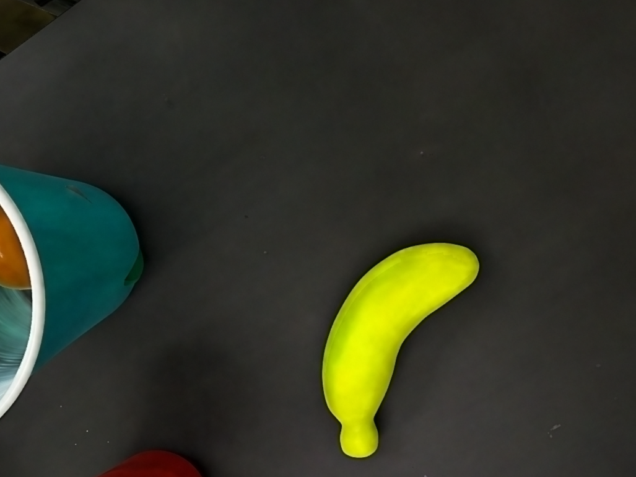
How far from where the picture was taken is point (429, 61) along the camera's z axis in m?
0.301

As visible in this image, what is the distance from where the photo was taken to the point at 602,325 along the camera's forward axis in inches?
11.81

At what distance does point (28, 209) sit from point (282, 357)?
13.4 centimetres

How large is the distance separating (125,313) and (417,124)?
0.492 feet

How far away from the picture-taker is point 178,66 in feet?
1.036

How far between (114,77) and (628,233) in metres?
0.221

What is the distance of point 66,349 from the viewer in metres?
0.335

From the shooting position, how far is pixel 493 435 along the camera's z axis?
0.310m

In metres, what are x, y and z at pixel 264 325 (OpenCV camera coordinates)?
(-0.023, 0.037, 0.320)

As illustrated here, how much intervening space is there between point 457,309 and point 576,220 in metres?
0.059

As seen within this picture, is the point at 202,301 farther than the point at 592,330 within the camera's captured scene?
Yes

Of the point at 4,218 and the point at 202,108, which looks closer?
the point at 4,218

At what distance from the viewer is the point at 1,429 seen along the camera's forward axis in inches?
13.49

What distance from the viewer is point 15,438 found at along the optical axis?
1.122 feet

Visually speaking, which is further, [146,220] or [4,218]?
[146,220]

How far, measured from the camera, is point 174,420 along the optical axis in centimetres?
33.0

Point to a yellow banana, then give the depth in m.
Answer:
[405,297], 0.282 m

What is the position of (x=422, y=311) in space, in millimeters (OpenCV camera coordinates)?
(40, 28, 286)
